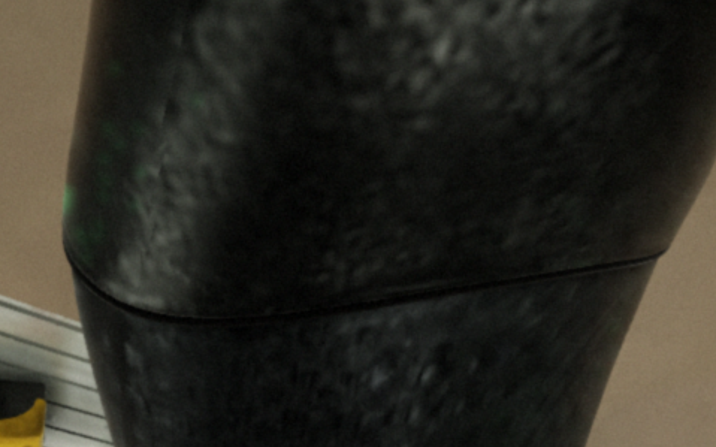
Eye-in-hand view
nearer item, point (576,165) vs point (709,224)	Point (576,165).
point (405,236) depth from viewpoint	6 centimetres.
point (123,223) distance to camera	7 centimetres.
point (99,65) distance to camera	6 centimetres.
